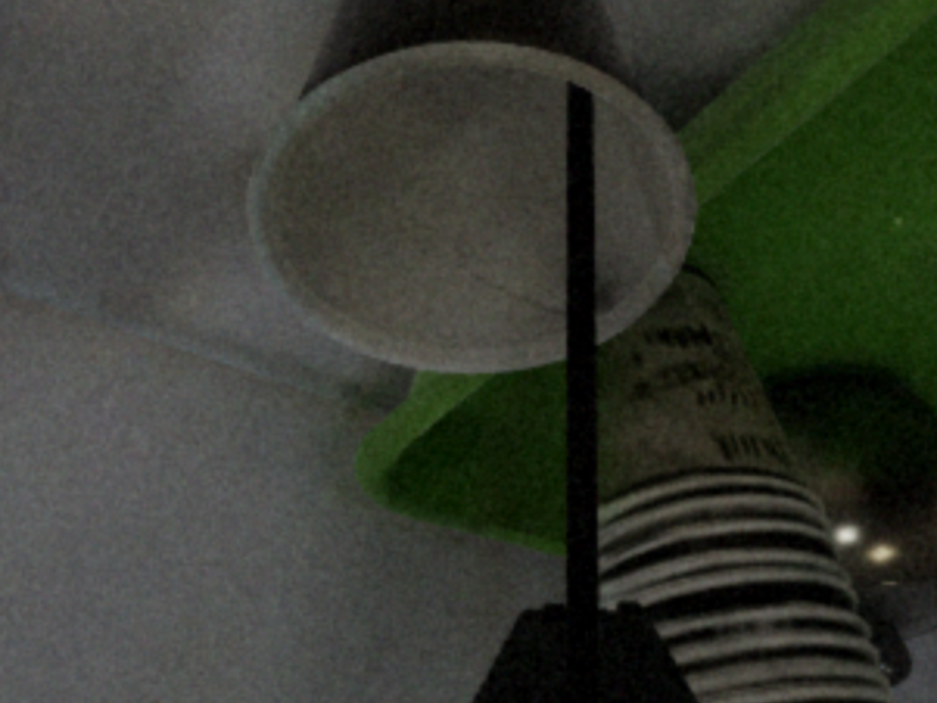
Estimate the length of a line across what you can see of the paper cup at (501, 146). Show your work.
True span ≈ 6.5 cm
Opposite edges: (315, 58), (690, 237)
Span in pixels = √((690 − 315)² + (237 − 58)²) = 416 px
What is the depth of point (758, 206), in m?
0.237
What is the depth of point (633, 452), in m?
0.196
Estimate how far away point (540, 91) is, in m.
0.190
